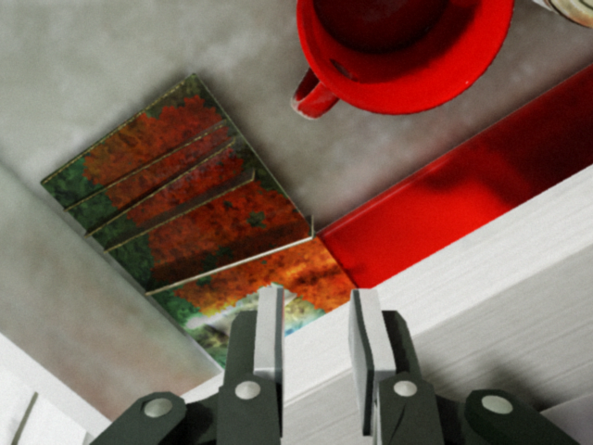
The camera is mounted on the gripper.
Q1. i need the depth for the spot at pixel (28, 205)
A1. 37.8 centimetres.

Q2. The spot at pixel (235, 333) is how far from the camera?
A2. 15.8 centimetres.

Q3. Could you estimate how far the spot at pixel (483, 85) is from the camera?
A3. 35.8 centimetres.

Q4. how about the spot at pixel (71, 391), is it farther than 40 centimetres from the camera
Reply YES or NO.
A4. NO.

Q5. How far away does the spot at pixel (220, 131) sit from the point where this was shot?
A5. 35.5 centimetres.

